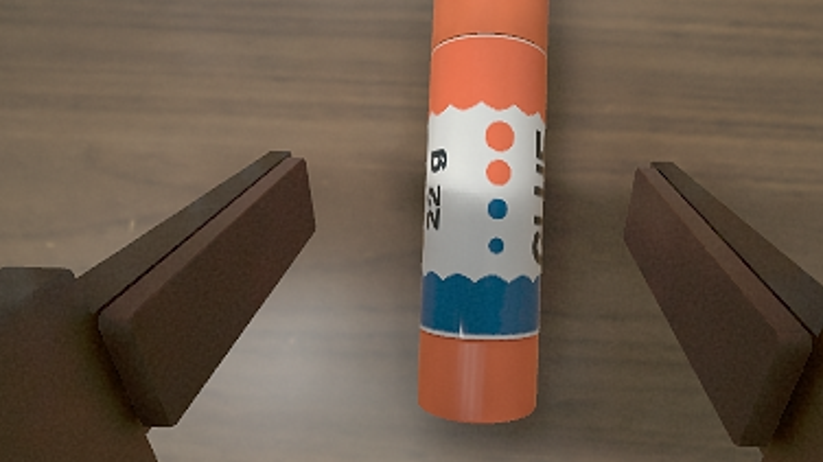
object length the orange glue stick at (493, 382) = 3.1 inches.
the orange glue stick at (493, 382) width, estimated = 1.0 inches.
